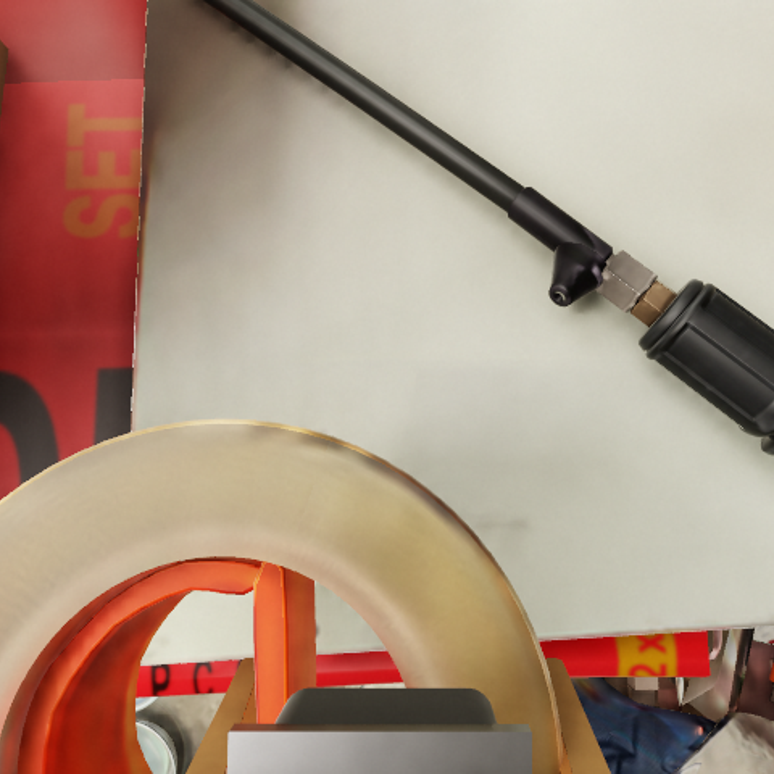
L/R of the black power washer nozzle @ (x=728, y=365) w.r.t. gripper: right
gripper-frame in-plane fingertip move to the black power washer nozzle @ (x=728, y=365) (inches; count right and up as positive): 4.6, 1.7
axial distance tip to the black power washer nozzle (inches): 4.5
